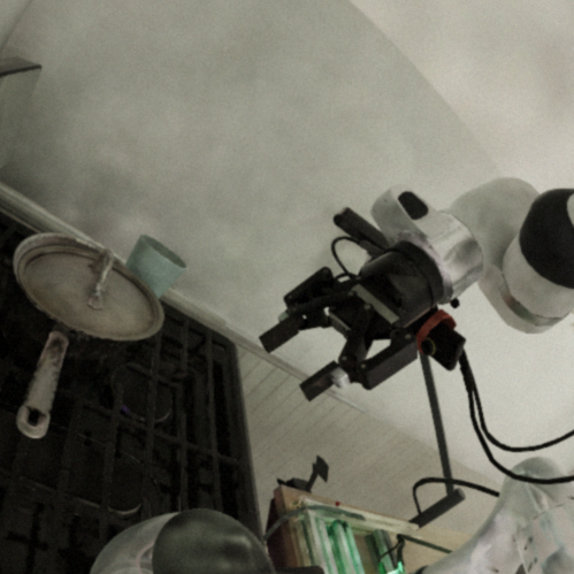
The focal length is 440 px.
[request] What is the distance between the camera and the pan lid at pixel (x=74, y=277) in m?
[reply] 0.472
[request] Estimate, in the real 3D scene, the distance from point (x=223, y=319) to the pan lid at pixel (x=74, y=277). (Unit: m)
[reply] 0.470
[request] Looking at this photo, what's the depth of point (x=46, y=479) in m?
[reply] 0.397
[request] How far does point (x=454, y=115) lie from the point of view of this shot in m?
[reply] 0.757
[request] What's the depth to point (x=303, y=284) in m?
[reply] 0.447
